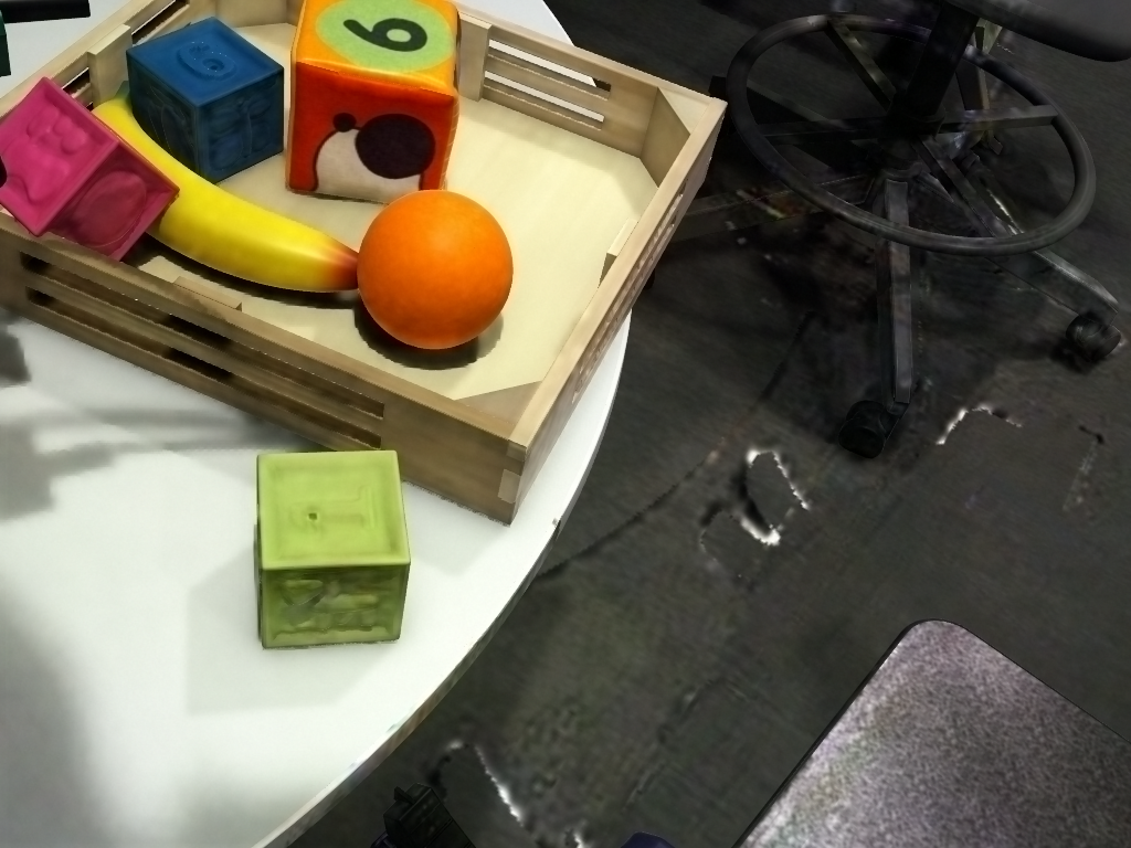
[request] the light green block located at (325, 560) how wide
Tell me briefly.
[reply] 2.1 inches or so.
[request] Jaw opening for the orange fruit located at (404, 262)? Answer in a sentence.
[reply] It's about 2.7 inches across.
[request] Which one is closer up, the light green block located at (325, 560) or the swivel chair located at (857, 183)? Tell me briefly.
[reply] Looks like the light green block.
